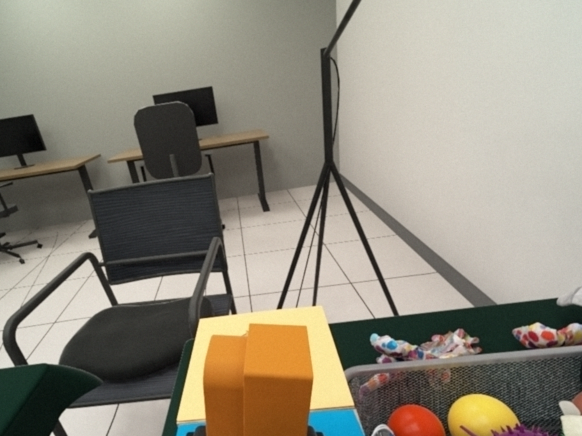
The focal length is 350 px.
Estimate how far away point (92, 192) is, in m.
1.217
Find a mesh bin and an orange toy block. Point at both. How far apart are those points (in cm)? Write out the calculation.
Mesh bin: pixel (445, 364), depth ≈ 36.0 cm
Orange toy block: pixel (246, 415), depth ≈ 13.1 cm
Difference across the image ≈ 21.1 cm
Depth difference = 36.0 − 13.1 = 22.9 cm
Total distance = √(difference across the image² + depth difference²) = √(21.1² + 22.9²) = 31.1 cm
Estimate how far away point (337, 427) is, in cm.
22.5
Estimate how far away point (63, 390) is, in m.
0.592
